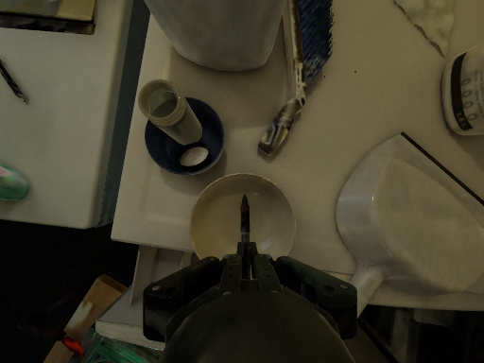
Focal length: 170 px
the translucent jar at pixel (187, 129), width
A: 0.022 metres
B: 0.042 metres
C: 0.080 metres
B
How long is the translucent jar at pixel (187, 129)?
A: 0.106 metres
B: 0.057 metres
A
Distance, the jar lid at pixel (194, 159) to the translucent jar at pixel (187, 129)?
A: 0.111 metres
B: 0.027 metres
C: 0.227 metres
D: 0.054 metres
D
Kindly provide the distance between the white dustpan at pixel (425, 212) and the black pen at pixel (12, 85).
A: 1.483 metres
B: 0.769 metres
B
